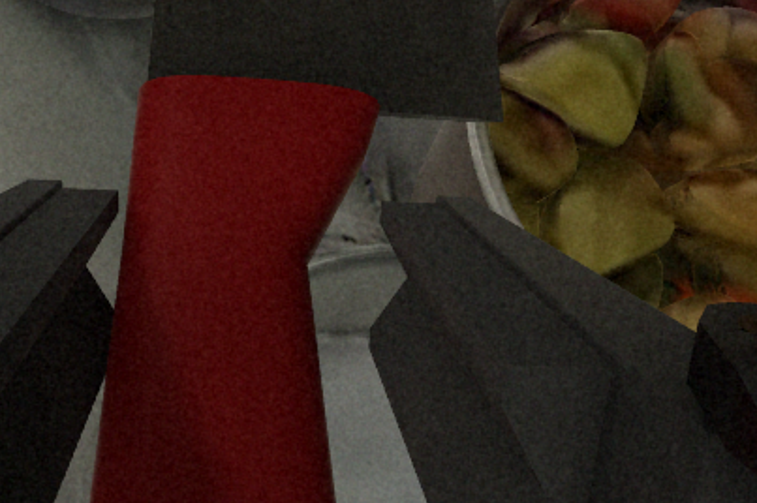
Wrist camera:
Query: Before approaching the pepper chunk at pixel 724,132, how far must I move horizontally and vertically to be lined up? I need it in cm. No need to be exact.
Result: right: 11 centimeters, then up: 1 centimeter
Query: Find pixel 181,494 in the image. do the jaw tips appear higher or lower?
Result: higher
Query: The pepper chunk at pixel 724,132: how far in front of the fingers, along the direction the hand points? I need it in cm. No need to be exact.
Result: 8 centimeters
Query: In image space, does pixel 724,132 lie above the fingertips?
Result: yes
